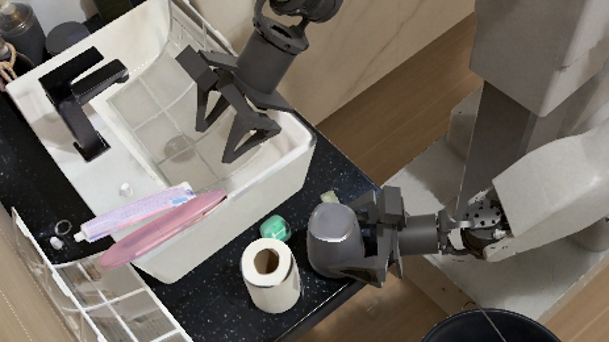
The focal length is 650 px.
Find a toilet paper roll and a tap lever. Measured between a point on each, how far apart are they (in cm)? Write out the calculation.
Toilet paper roll: at (267, 282), depth: about 87.2 cm
Tap lever: at (62, 82), depth: about 83.5 cm
Gap across the image: about 37.0 cm
Depth gap = 87.2 - 83.5 = 3.7 cm
Distance = sqrt(gap across the image^2 + depth gap^2) = sqrt(37.0^2 + 3.7^2) = 37.2 cm
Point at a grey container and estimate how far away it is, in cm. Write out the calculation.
Position in the image: (325, 232)
Opposite edges: (308, 240), (363, 240)
Span in pixels = 363 - 308 = 55 px
True span: about 8.1 cm
Depth = focal length * true span / span in pixels = 650 * 8.1 / 55 = 95.7 cm
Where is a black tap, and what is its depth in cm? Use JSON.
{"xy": [87, 149], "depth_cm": 94.1}
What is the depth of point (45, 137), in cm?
98.6
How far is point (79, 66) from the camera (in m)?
0.844
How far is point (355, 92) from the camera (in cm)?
211.6
